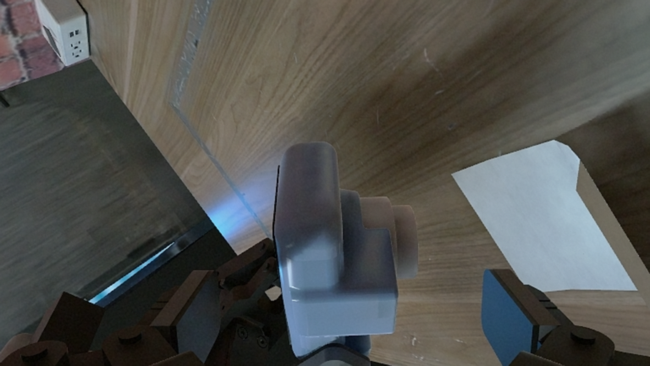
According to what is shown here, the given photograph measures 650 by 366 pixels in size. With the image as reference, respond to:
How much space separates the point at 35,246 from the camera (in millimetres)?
1748

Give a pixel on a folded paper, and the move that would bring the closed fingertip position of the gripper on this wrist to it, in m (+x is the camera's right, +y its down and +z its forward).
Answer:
(531, 197), offset (0.117, -0.027, 0.123)

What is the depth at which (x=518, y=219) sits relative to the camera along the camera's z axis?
0.959 feet

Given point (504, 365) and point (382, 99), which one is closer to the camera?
point (504, 365)

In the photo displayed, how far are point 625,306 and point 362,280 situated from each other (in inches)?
8.54

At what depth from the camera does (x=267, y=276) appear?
22.3cm

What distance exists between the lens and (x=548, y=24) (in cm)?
21.4

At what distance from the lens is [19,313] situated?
1679 mm

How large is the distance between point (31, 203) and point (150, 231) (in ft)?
1.475

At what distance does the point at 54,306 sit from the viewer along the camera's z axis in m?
0.251

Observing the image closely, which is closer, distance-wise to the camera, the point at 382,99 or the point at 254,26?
the point at 382,99

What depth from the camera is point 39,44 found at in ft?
2.762

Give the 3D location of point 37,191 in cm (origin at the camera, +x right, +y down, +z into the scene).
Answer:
(-113.3, 3.2, 179.5)

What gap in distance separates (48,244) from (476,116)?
191.3cm

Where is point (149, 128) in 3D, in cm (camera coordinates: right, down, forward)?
(-31.1, -9.7, 80.6)

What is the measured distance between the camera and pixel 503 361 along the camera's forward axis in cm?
12.8

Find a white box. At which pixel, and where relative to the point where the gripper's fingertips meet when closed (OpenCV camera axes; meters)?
[65, 38], offset (-0.413, -0.261, 0.558)

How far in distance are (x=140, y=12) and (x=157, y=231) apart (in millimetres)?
1536

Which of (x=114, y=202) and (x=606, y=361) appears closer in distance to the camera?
(x=606, y=361)
